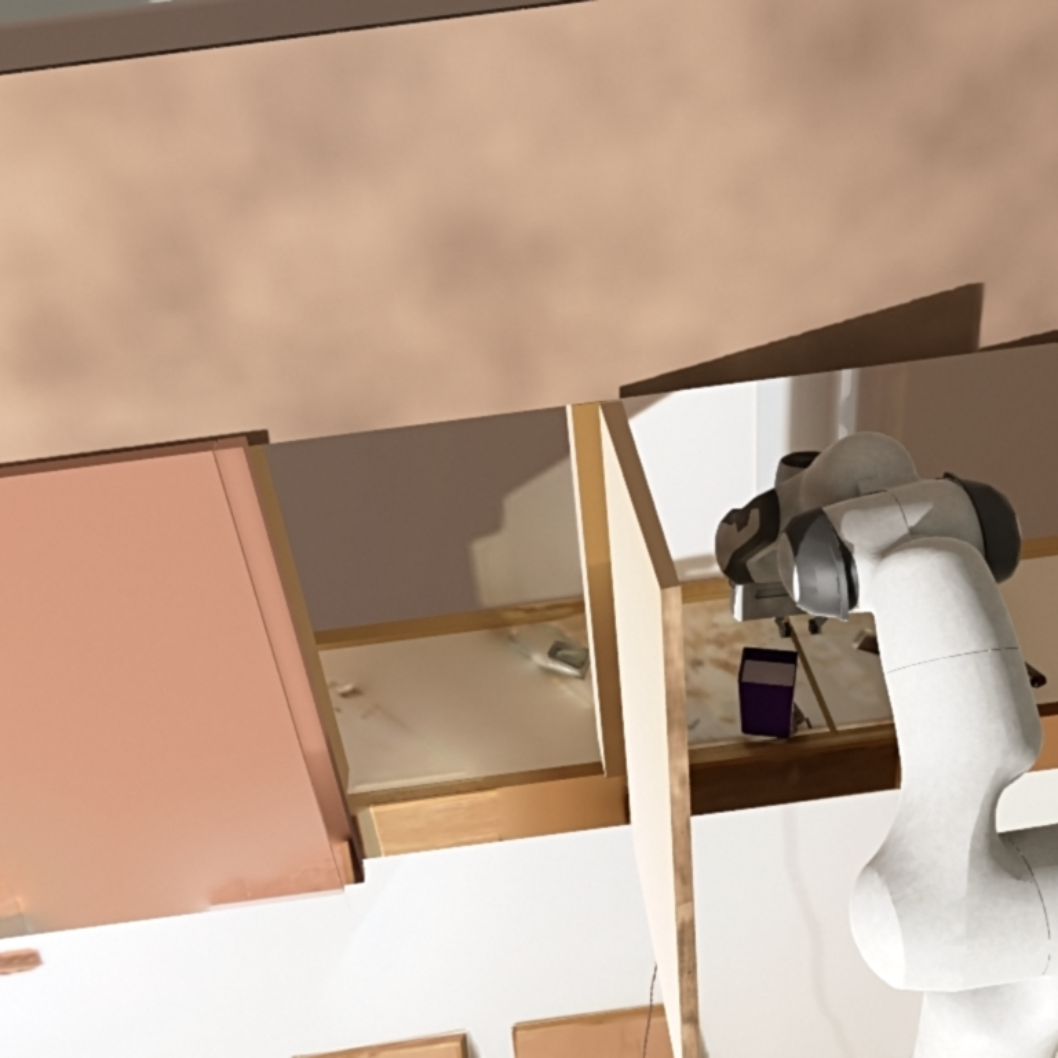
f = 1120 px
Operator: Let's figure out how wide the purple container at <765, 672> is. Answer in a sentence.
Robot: For the purple container at <765, 672>, the width is 0.07 meters.
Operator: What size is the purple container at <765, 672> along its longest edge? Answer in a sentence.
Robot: The actual length of the purple container at <765, 672> is close to 0.12 meters.
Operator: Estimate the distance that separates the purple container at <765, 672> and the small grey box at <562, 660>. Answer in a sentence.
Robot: The purple container at <765, 672> and the small grey box at <562, 660> are 0.31 meters apart.
